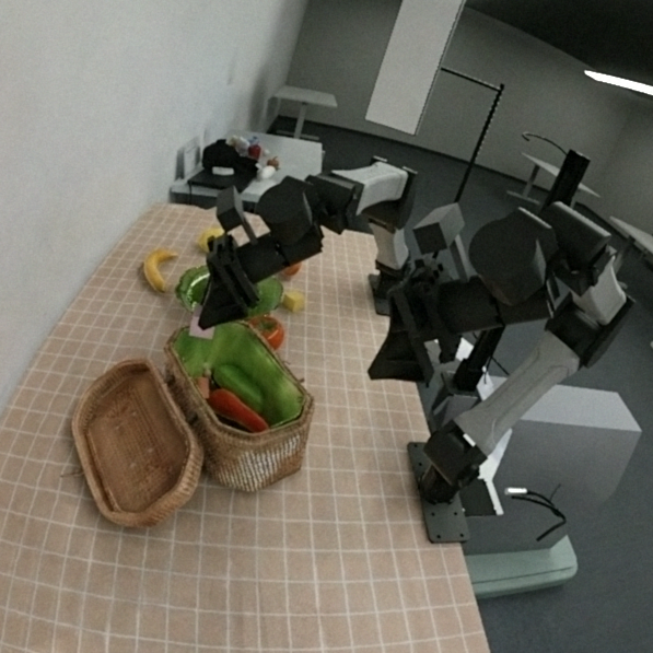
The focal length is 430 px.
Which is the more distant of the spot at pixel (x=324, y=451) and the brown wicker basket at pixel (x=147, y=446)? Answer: the spot at pixel (x=324, y=451)
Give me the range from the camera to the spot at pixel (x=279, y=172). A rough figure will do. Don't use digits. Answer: one hundred ninety-one centimetres
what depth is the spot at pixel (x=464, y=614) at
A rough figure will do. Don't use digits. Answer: forty-seven centimetres
